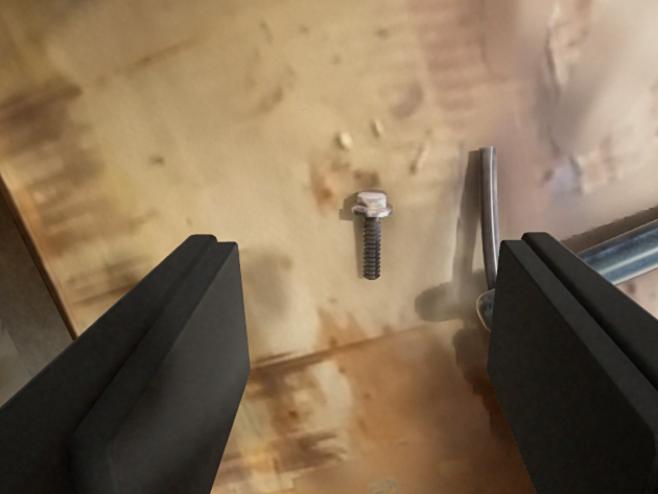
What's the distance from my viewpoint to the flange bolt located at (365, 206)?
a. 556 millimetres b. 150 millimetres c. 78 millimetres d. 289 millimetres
b
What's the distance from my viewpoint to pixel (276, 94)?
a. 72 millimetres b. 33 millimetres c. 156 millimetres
c
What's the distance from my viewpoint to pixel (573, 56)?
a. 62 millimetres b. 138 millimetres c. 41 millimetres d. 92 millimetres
b
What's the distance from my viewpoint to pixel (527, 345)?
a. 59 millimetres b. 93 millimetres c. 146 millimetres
a
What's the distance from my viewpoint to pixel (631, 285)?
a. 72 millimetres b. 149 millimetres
b
